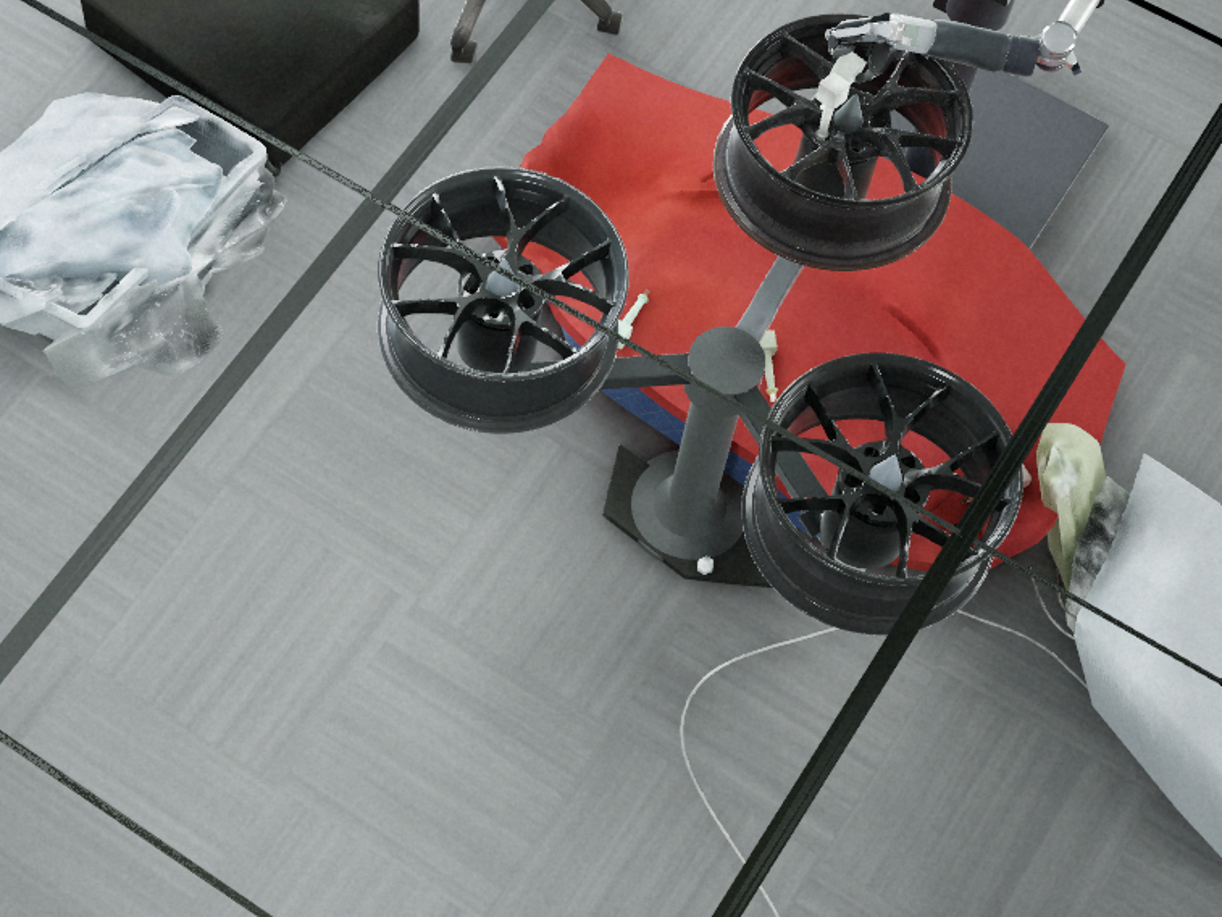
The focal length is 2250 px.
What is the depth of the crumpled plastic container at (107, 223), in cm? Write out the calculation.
Physical span ≈ 58.1 cm
Edge pixels: (4, 150), (203, 292)
Span in pixels = √((203 − 4)² + (292 − 150)²) = 244 px
Depth = focal length × physical span ÷ span in pixels = 2250 × 58.1 ÷ 244 = 535.8 cm
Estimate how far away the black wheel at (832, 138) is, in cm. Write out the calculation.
Physical span ≈ 42.1 cm
Edge pixels: (731, 105), (950, 178)
Span in pixels = √((950 − 731)² + (178 − 105)²) = 231 px
Depth = focal length × physical span ÷ span in pixels = 2250 × 42.1 ÷ 231 = 410.1 cm
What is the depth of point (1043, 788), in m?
4.630
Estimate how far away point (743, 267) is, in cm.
489.7
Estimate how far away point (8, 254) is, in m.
4.957
